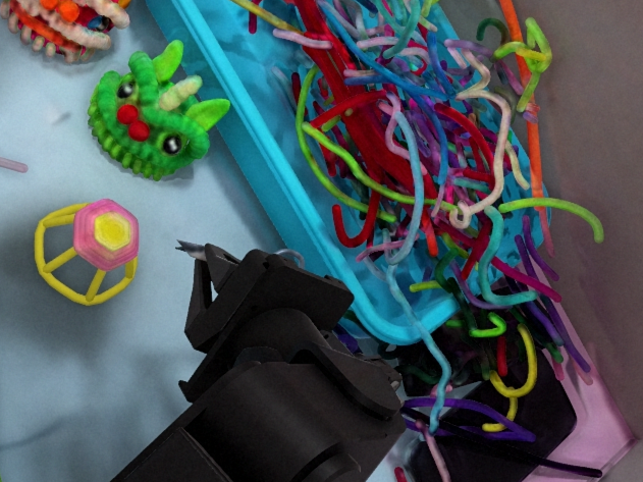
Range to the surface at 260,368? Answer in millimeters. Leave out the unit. 576
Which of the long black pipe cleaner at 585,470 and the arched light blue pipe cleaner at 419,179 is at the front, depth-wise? arched light blue pipe cleaner
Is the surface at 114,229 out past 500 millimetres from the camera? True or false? True
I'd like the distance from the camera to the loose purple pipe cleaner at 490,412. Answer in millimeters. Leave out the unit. 947
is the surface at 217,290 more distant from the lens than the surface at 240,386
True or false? True
